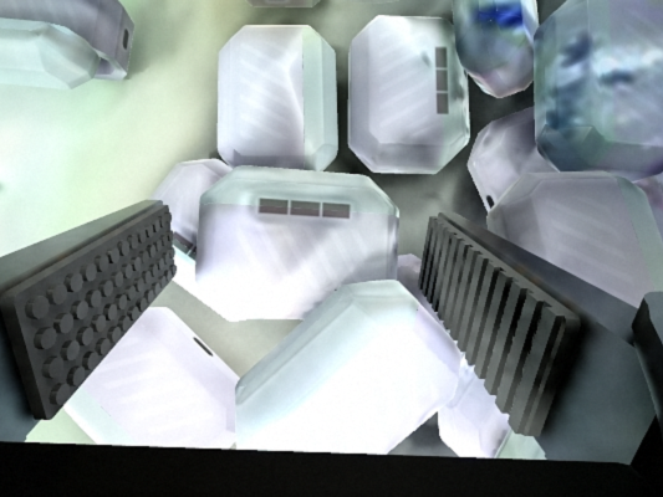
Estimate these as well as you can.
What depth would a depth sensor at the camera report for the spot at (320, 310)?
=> Around 85 millimeters.
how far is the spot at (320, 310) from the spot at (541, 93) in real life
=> Around 99 millimeters.
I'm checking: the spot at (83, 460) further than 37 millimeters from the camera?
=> No.
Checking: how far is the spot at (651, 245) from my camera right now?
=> Around 98 millimeters.
